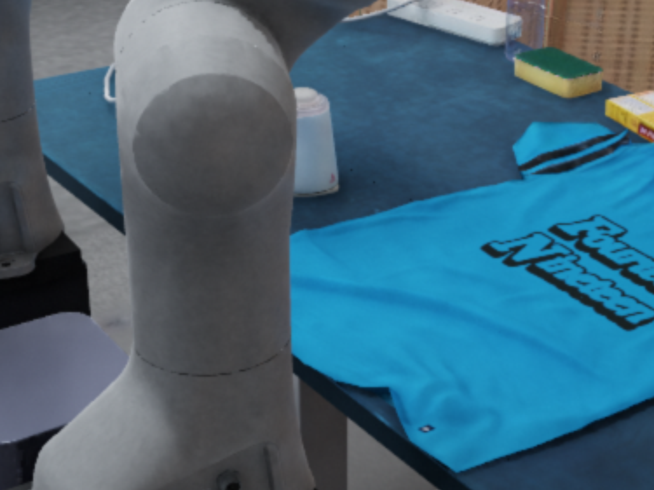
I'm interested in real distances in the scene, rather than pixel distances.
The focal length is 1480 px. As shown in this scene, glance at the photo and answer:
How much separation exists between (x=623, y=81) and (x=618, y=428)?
145.5cm

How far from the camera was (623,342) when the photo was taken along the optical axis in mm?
1355

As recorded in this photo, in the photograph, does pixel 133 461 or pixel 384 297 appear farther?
pixel 384 297

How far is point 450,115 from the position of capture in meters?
1.844

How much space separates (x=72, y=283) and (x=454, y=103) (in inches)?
23.11

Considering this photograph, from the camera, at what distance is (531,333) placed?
1349 mm

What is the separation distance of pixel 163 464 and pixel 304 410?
109.4 cm

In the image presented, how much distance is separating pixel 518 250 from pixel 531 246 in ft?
0.051

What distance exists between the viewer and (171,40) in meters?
0.912

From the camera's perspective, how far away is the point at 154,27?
948 millimetres

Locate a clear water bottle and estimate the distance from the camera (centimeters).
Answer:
[529, 9], 196.3 centimeters

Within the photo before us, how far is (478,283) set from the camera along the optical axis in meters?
1.459

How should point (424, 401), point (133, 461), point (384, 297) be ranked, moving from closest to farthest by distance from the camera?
point (133, 461) → point (424, 401) → point (384, 297)

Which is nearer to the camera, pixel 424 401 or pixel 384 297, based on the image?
pixel 424 401

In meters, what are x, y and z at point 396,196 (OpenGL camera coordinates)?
(0.077, 0.054, -1.641)

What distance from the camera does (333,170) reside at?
164.7cm

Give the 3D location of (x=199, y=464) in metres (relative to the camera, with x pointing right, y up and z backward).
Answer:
(-0.085, -0.149, -1.045)

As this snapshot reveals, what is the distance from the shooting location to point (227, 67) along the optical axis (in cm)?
88.4
